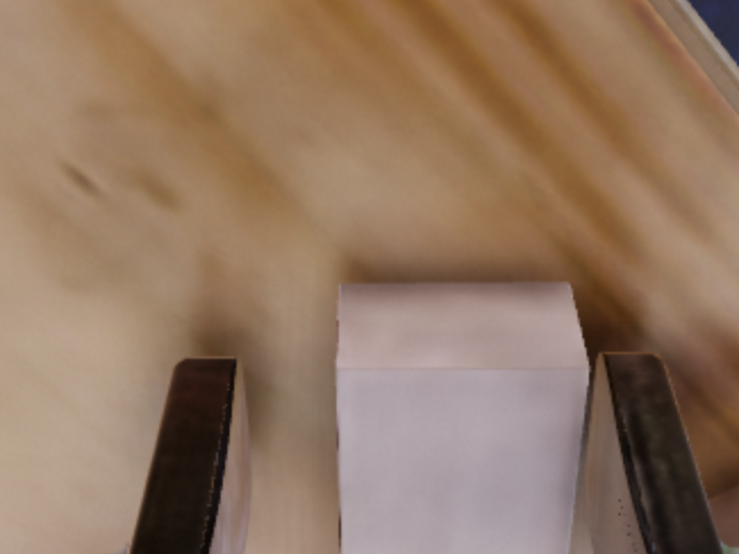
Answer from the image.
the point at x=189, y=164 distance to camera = 12.6 cm
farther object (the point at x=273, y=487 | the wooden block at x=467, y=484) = The point at x=273, y=487
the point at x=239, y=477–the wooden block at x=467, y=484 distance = 2.4 cm
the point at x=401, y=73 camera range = 12.0 cm
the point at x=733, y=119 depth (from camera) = 12.3 cm
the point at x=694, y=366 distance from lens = 14.0 cm
